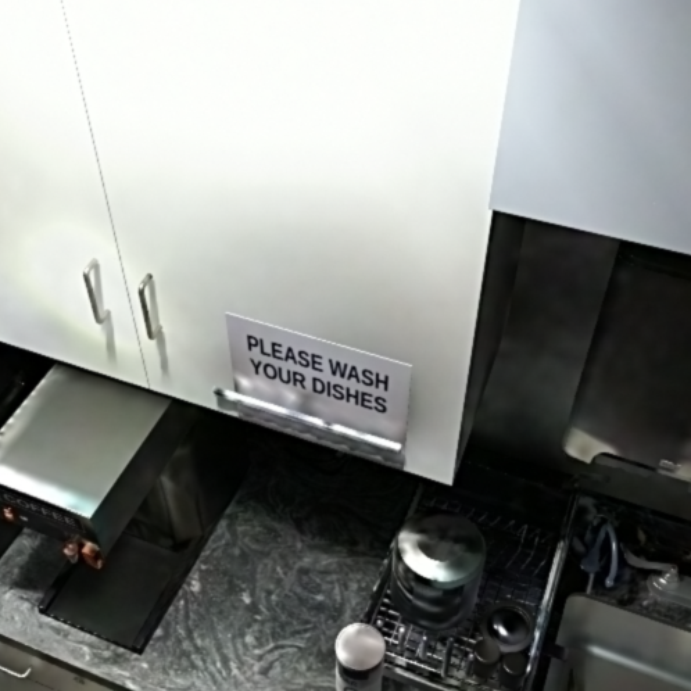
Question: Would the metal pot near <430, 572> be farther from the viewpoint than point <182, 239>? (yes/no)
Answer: Yes.

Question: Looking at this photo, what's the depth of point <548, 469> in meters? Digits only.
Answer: 1.66

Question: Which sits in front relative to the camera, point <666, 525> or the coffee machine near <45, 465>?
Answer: coffee machine near <45, 465>

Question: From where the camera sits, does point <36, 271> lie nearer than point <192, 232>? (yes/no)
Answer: No.

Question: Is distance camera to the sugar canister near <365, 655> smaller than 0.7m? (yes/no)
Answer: No.

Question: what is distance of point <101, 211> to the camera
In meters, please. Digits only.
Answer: 1.17

